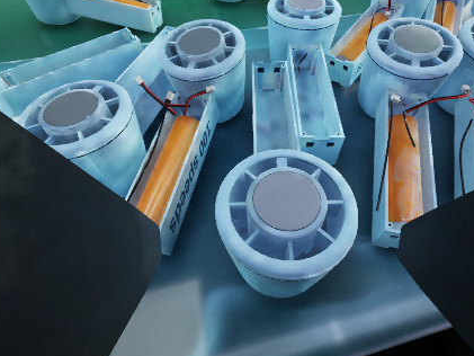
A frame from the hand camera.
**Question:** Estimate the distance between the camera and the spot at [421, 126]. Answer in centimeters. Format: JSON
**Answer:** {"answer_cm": 18.9}

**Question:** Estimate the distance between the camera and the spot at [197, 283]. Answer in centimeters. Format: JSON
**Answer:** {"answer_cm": 15.7}

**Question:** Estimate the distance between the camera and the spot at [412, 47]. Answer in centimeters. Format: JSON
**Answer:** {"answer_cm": 18.8}

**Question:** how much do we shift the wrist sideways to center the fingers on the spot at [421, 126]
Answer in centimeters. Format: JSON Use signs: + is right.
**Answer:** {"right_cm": 9.9}

